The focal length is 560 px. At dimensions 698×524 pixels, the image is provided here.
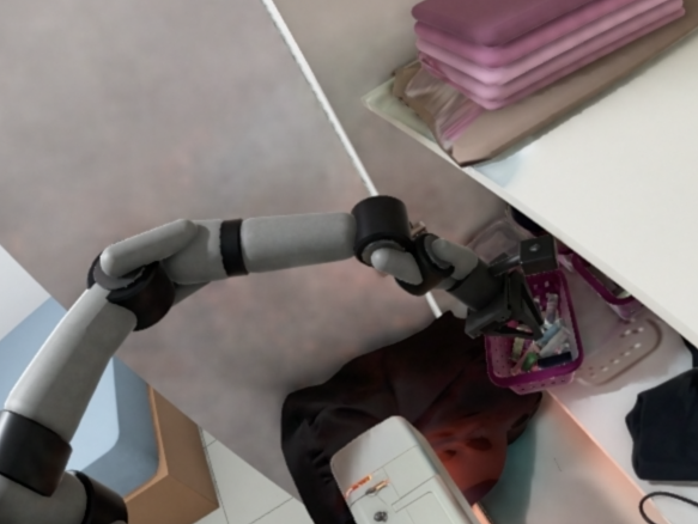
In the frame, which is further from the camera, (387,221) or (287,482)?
(287,482)

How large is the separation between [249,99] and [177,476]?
4.992 feet

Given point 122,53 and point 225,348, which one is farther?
point 225,348

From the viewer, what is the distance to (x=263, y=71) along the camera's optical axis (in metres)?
0.659

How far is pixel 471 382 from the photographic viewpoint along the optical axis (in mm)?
828

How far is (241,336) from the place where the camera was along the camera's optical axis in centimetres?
84.6

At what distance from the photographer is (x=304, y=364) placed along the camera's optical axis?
922 mm

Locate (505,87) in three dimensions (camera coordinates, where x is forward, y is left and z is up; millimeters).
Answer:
(534, -158, 179)

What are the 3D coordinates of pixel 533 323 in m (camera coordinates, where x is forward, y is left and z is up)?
(0.654, -0.226, -0.075)

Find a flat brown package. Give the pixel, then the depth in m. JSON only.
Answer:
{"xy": [460, 122], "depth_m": 0.561}

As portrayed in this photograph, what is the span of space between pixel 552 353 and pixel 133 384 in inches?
66.34

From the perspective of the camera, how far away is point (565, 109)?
510 mm

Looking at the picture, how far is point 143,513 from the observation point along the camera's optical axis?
69.68 inches

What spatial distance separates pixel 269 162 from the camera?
72.3cm

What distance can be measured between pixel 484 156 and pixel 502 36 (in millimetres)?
125

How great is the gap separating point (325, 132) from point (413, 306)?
1.185 feet

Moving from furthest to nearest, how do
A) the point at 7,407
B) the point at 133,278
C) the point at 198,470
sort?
the point at 198,470 > the point at 133,278 > the point at 7,407

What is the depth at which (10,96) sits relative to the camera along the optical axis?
0.552m
